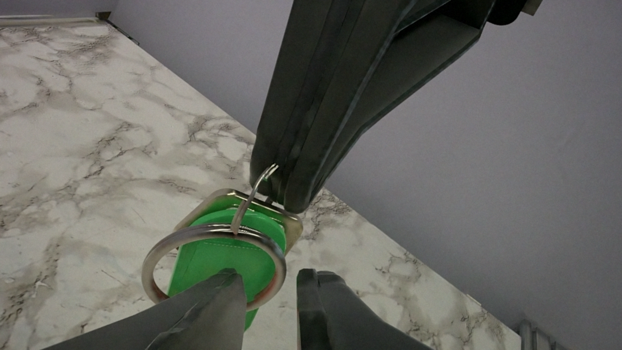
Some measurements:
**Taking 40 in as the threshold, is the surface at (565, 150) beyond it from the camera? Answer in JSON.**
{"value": false}

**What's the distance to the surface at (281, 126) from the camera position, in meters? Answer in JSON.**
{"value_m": 0.103}

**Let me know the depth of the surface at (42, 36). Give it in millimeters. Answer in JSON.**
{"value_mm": 657}

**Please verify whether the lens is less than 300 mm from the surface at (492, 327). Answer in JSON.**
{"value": false}

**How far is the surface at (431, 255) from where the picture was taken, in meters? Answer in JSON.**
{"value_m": 0.762}

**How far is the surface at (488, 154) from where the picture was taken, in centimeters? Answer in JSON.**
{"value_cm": 69.7}

